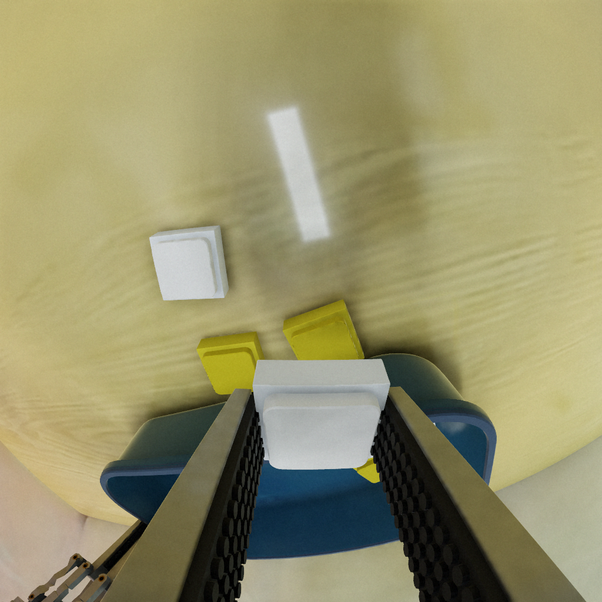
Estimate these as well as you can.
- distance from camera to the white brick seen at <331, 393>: 65 millimeters
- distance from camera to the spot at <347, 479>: 214 millimeters
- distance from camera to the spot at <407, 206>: 122 millimeters
